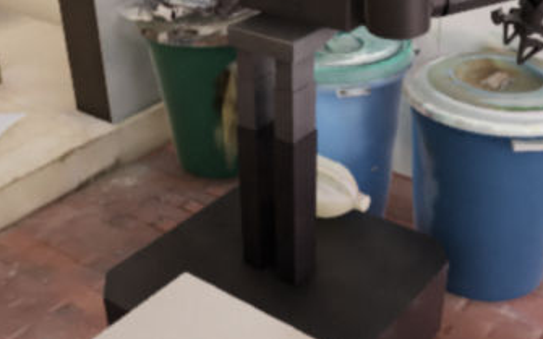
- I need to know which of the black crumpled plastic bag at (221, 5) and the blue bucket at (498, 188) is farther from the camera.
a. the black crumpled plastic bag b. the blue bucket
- a. the black crumpled plastic bag
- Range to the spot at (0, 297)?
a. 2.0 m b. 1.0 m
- a. 2.0 m
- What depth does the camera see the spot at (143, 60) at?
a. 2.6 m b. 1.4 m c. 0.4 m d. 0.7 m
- a. 2.6 m
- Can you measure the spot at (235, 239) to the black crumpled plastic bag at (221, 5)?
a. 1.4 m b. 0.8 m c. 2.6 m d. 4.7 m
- b. 0.8 m
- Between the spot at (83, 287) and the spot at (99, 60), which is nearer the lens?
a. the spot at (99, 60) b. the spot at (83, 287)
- b. the spot at (83, 287)
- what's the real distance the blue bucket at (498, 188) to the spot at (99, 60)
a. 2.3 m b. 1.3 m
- b. 1.3 m
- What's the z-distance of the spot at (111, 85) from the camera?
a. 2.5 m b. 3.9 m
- a. 2.5 m
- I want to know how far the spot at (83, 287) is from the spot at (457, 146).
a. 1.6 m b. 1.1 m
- b. 1.1 m
